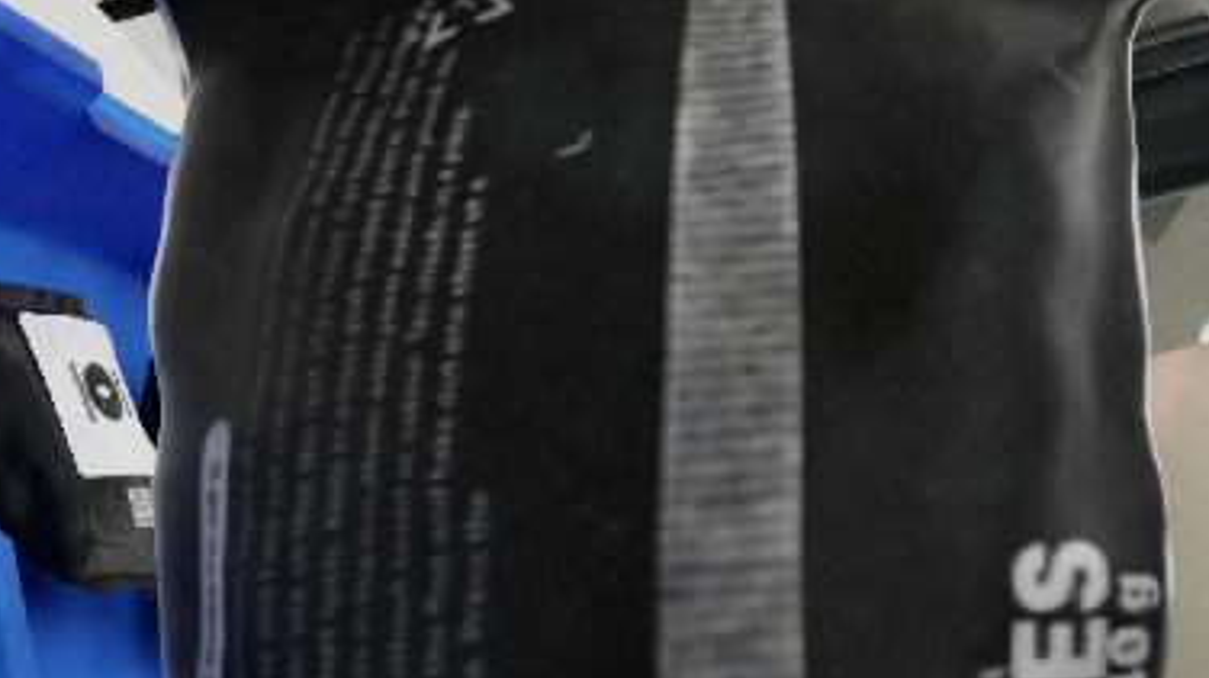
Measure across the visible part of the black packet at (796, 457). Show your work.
Real size ≈ 6.8 cm
Edge pixels: (154, 457), (1160, 457)
Apparent size = 1160 − 154 = 1006 px
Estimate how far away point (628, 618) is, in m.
0.077
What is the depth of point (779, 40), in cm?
9.7
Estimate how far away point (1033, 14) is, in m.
0.096
